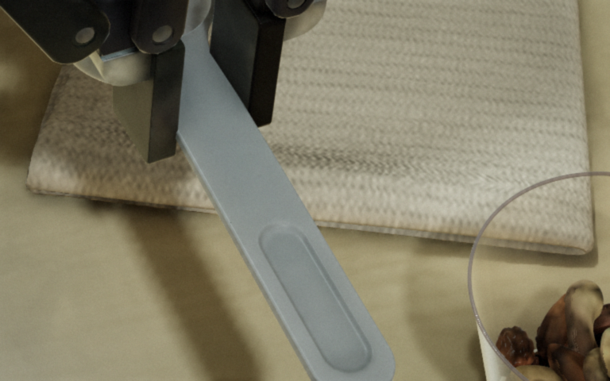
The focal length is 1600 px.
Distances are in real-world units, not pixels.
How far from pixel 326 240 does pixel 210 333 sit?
5.5 cm

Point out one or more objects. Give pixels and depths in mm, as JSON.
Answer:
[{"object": "cashew", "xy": [578, 325], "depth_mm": 479}, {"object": "almond", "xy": [548, 330], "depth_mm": 482}]

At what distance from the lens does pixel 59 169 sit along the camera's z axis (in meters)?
0.527

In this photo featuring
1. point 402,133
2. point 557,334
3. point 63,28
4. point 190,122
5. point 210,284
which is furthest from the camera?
point 402,133

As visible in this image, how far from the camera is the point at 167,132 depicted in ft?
1.206

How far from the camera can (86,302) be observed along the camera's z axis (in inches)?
20.28

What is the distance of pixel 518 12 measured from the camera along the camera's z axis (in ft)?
1.964

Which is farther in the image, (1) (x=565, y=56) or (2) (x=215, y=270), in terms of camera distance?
(1) (x=565, y=56)

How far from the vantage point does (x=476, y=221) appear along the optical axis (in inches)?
20.86

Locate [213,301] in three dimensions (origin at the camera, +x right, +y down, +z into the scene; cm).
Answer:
(-3.0, 3.6, 51.8)

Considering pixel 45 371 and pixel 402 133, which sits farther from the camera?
pixel 402 133

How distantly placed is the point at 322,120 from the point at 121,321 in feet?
0.345

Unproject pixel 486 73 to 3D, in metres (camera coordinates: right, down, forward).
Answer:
(0.066, -0.042, 0.579)

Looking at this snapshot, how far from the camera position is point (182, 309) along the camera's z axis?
0.515m

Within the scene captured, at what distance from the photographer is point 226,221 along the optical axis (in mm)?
354

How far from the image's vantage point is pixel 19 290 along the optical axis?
0.516 meters

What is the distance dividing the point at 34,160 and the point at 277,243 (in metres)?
0.195

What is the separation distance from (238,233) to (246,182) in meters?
0.016
